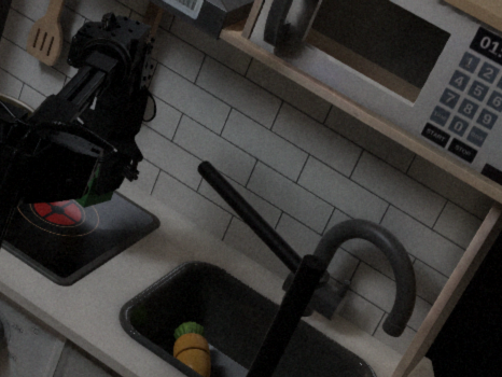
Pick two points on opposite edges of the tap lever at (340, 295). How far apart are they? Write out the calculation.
Actual span: about 4.6 cm
Edge pixels: (326, 317), (350, 282)
Span in pixels = sqrt((350 - 326)^2 + (317 - 282)^2) = 42 px
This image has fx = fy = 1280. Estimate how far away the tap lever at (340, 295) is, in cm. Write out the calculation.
Depth = focal length * actual span / span in pixels = 1280 * 4.6 / 42 = 140.2 cm
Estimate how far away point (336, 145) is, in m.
1.302
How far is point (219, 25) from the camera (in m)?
1.204
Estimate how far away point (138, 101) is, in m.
1.237
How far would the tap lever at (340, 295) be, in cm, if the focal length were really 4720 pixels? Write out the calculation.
Depth = focal length * actual span / span in pixels = 4720 * 4.6 / 42 = 517.0 cm
